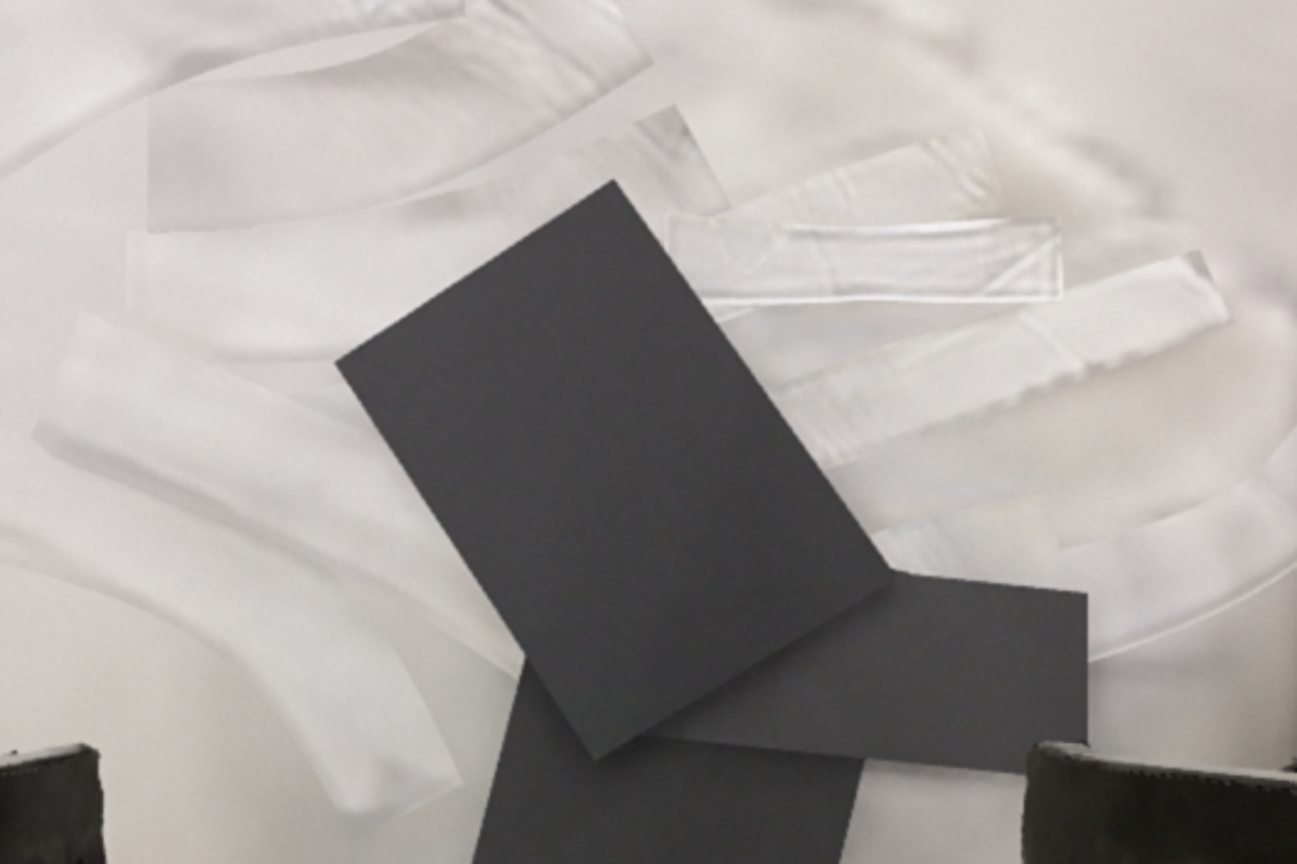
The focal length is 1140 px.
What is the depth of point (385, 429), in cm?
23.1
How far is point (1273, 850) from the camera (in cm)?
7.4
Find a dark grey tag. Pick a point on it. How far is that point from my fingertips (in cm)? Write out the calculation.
Where the fingertips would meet: at (563, 811), depth: about 10.8 cm
Dark grey tag: at (658, 552), depth: about 22.7 cm
Ahead = object depth - fingertip depth = 22.7 - 10.8 = 11.9 cm
Right of the fingertips: about 2.4 cm
Down from the fingertips: about -2.1 cm
Total distance = sqrt(ahead^2 + right^2 + down^2) = sqrt(11.9^2 + 2.4^2 + (-2.1)^2) = 12.3 cm
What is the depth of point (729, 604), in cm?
22.5
